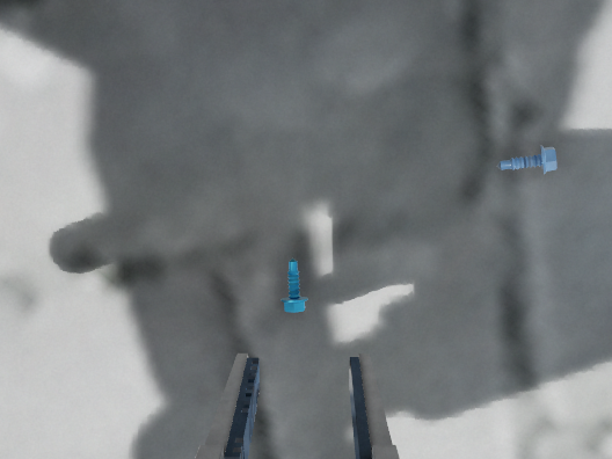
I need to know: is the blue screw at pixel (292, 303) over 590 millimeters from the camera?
no

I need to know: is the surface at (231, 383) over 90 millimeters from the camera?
yes

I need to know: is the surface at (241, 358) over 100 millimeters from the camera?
yes

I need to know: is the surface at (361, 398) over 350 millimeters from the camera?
no

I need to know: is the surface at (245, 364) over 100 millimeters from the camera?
yes

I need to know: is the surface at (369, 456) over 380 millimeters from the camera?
no

